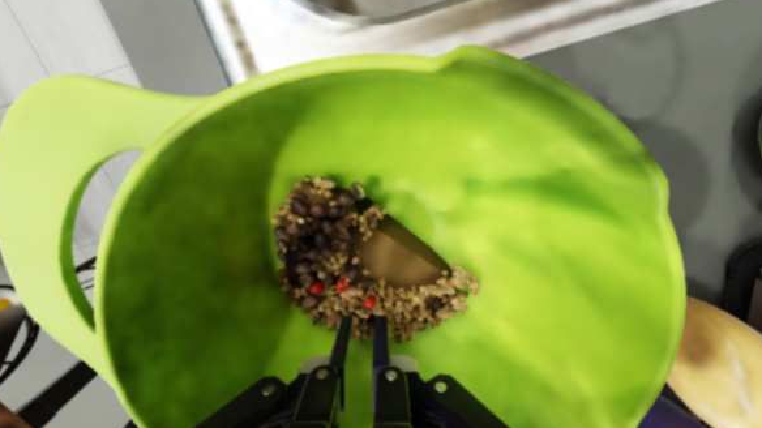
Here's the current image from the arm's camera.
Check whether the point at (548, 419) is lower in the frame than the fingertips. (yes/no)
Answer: Yes
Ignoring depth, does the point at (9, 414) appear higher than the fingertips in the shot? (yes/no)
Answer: No
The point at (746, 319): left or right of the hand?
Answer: Right
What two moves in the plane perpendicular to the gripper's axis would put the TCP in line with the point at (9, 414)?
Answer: 38.2 centimeters left; 16.9 centimeters down
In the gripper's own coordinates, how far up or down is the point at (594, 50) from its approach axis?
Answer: 15.6 centimeters up
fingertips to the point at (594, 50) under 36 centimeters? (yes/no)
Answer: Yes
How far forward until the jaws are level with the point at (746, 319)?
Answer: 2.3 centimeters
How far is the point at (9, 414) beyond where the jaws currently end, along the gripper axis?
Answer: 11.4 centimeters
